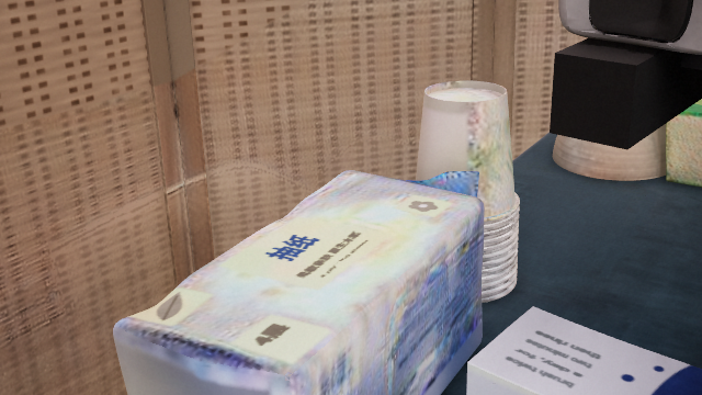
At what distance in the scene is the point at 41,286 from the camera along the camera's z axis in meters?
1.103

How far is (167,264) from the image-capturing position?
127.0 cm

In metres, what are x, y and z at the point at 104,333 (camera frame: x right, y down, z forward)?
(-0.353, 0.194, 1.205)

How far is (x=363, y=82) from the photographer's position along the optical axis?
127.3 cm

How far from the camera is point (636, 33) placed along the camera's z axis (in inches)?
9.51

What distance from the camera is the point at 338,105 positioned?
50.22 inches

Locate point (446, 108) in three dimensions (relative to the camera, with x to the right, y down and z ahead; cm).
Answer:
(6.1, -5.7, 53.1)

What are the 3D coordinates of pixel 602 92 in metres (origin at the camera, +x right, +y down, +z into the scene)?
(0.072, -0.030, 0.242)

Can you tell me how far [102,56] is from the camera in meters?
1.095

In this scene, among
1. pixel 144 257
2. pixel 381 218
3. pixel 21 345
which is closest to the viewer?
pixel 381 218

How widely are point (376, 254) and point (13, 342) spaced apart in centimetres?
82.4

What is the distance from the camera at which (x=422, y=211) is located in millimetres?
467

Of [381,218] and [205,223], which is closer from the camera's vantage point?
[381,218]

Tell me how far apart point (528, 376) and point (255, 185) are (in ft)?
3.240

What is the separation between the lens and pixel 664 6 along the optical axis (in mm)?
235

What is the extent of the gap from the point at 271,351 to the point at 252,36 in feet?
3.007

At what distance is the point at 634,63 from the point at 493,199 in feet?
1.034

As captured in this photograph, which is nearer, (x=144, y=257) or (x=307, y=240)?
(x=307, y=240)

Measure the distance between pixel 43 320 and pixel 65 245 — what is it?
105mm

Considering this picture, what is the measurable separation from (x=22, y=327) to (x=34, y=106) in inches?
11.42

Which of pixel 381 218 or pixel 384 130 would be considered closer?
pixel 381 218

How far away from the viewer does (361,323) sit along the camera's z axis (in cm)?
36.9

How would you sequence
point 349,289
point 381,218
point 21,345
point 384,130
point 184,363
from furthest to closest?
point 384,130
point 21,345
point 381,218
point 349,289
point 184,363
